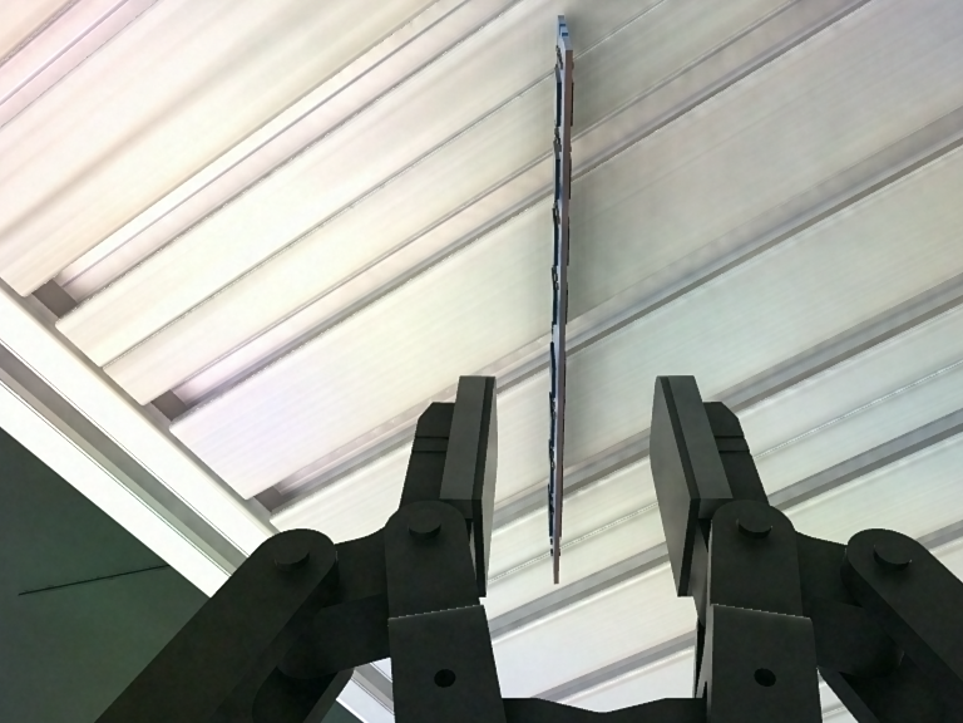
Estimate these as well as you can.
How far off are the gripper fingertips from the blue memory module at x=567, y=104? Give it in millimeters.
61 millimeters

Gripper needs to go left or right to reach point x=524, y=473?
left

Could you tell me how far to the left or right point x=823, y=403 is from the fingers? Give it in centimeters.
6.9 centimeters to the right

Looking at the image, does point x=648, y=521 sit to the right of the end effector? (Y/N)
Y

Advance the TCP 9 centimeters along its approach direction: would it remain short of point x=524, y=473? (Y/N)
N

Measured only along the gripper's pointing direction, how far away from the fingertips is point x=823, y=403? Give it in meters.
0.056 meters

